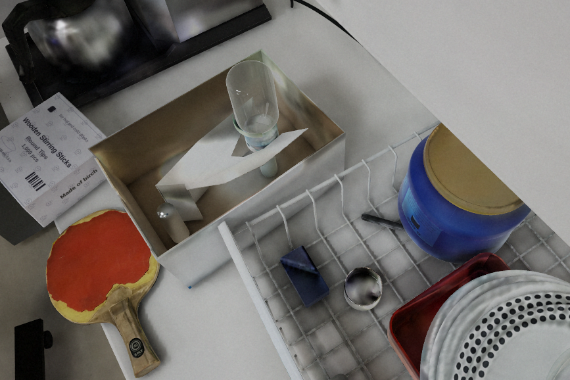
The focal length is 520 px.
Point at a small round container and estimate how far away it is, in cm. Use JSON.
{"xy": [370, 287], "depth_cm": 72.4}
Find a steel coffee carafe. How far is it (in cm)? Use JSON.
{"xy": [77, 37], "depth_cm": 85.7}
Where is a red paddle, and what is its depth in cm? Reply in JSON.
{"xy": [95, 278], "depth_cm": 72.8}
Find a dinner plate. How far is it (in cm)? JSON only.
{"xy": [524, 303], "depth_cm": 63.3}
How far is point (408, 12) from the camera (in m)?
0.292
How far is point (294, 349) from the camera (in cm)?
68.7
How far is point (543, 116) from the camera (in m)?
0.242
